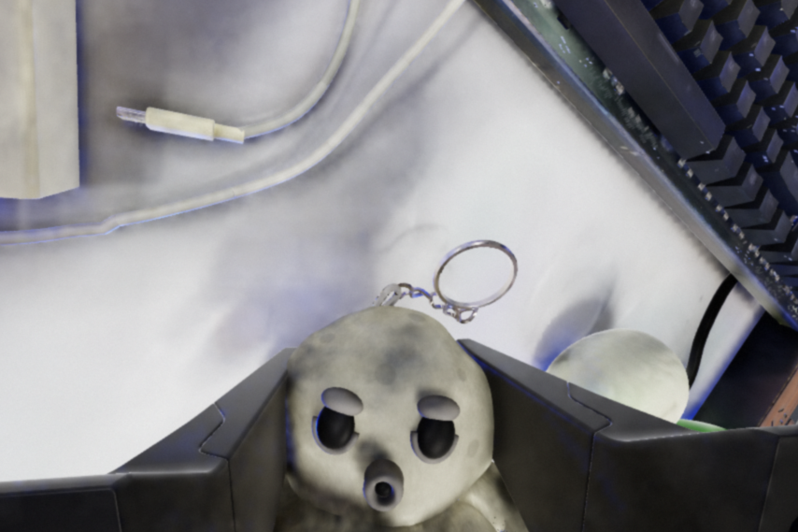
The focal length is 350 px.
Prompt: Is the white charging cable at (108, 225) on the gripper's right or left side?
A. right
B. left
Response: B

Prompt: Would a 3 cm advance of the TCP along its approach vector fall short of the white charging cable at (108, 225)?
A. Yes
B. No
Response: B

